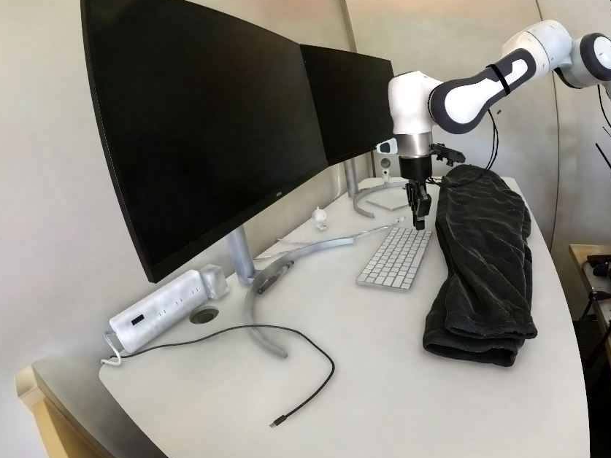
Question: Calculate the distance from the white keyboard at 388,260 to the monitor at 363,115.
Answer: Somewhere around 55.7 centimetres.

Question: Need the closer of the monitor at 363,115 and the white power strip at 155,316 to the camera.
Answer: The white power strip is nearer.

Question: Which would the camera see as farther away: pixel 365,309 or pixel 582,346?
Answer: Pixel 582,346 is the more distant one.

